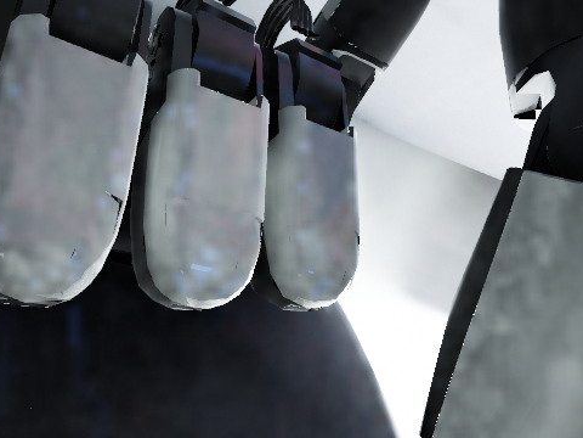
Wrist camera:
What's the camera's distance to point <492, 326> in cm? -> about 6.1 cm
What's the camera's distance to point <312, 73> in cm? -> about 9.1 cm
What's the camera's distance to point <367, 65> in cm? -> about 12.4 cm
What's the camera's distance to point <486, 55> in cm? -> about 26.9 cm
What's the camera's distance to point <339, 185> in cm? -> about 8.2 cm
